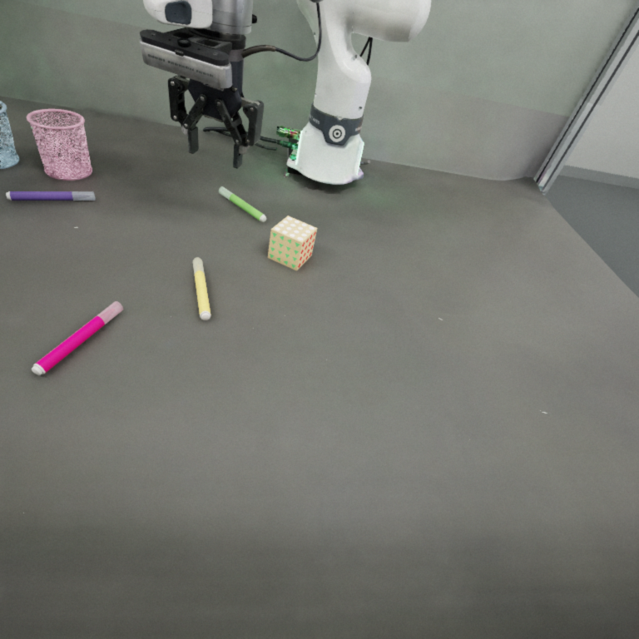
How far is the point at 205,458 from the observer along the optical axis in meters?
0.426

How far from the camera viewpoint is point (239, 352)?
1.770 feet

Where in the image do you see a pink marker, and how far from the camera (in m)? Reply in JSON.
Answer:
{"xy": [51, 359], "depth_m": 0.462}

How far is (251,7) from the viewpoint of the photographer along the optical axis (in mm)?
508

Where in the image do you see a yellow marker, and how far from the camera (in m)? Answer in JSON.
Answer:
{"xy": [200, 278], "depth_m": 0.610}

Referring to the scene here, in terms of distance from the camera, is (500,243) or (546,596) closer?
(546,596)

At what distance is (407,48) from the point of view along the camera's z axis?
976 millimetres

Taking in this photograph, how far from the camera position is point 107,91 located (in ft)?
3.273

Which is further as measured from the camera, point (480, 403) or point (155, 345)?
point (480, 403)

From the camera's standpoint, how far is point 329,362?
55.8cm

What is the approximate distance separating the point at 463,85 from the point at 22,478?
1.211 metres

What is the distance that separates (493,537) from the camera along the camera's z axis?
1.394 ft

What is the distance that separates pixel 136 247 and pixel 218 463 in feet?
1.342

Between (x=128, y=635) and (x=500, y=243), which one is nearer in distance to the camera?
(x=128, y=635)

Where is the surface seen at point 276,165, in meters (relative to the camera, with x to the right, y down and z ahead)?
(-0.107, -0.386, 0.991)

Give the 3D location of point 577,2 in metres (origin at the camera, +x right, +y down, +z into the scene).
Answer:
(0.608, -0.748, 0.933)

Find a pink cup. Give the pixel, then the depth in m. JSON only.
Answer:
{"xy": [71, 170], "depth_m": 0.784}

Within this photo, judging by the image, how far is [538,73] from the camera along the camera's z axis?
103.4cm

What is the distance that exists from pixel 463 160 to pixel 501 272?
0.523m

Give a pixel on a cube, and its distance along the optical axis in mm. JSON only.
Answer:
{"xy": [285, 249], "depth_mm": 677}

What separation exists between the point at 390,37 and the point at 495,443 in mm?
725

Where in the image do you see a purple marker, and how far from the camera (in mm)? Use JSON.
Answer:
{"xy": [40, 195], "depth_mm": 690}

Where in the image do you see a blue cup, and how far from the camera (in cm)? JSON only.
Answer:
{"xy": [6, 157], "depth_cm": 77.2}
